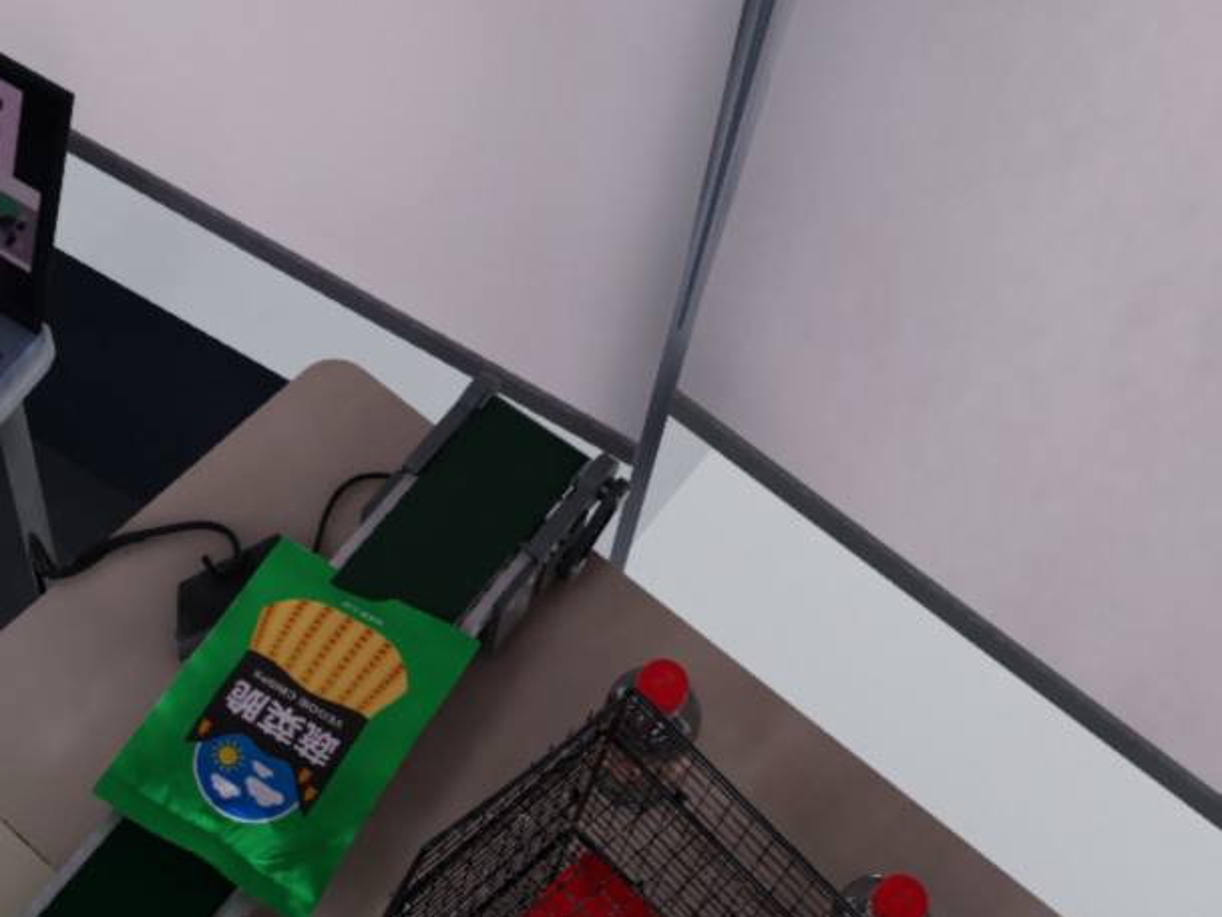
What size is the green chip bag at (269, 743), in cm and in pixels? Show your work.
Physical size ≈ 19.6 cm
Opposite edges: (198, 856), (362, 599)
Size in the image = √((362 − 198)² + (856 − 599)²) = 305 px
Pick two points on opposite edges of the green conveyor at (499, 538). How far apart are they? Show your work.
Physical size ≈ 13.8 cm
Opposite edges: (396, 469), (566, 583)
Size in the image = √((566 − 396)² + (583 − 469)²) = 205 px
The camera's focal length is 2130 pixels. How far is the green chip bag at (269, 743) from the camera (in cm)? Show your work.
Depth = focal length × physical size ÷ size in the image = 2130 × 19.6 ÷ 305 = 136.9 cm
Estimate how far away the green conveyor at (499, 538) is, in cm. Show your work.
Depth = focal length × physical size ÷ size in the image = 2130 × 13.8 ÷ 205 = 143.4 cm
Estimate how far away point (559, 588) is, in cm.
145.6
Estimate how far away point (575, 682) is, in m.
1.42
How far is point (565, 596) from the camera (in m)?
1.45
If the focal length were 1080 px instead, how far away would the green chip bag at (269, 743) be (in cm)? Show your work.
Depth = focal length × physical size ÷ size in the image = 1080 × 19.6 ÷ 305 = 69.4 cm
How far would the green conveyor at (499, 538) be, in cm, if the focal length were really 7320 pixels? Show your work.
Depth = focal length × physical size ÷ size in the image = 7320 × 13.8 ÷ 205 = 492.8 cm
